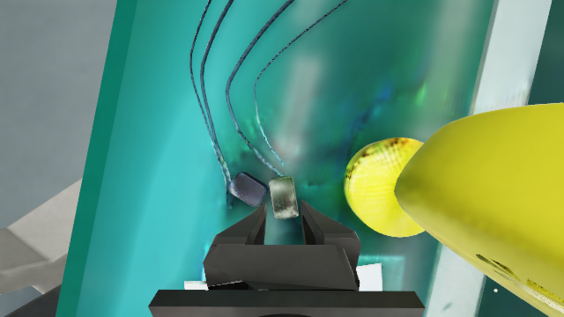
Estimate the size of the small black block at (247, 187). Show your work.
True size ≈ 3.7 cm
Edges: (233, 179), (264, 198)
Size in pixels = √((264 - 233)² + (198 - 179)²) = 36 px
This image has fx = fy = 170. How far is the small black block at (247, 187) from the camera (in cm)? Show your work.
Depth = focal length · true size / size in pixels = 170 · 3.7 / 36 = 17.5 cm
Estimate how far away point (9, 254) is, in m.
0.453
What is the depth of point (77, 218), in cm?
19.1
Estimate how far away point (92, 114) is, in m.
0.979
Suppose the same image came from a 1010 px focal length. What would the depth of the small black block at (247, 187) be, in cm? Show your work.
Depth = focal length · true size / size in pixels = 1010 · 3.7 / 36 = 103.8 cm
